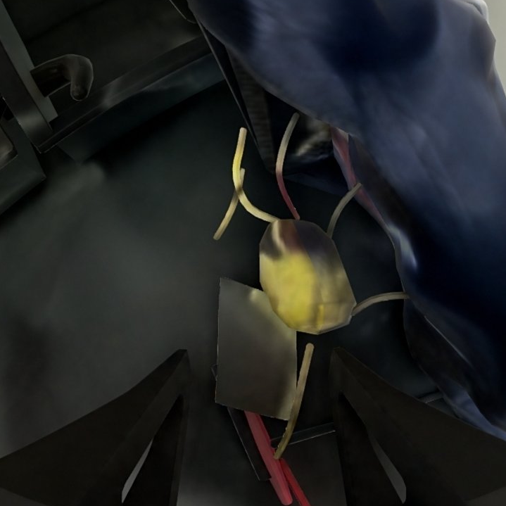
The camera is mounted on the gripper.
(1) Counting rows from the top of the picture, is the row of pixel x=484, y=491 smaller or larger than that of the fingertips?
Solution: The row number is larger for pixel x=484, y=491.
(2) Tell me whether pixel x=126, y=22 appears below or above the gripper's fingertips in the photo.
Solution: In the photo, pixel x=126, y=22 is above the gripper's fingertips.
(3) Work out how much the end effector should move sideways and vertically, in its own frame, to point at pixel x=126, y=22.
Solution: Shift 0.108 m to the left and 0.159 m up.
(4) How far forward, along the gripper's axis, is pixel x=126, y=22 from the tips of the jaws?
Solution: 0.193 m in the pointing direction.
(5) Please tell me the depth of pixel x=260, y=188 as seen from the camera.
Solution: It's about 0.161 m away.
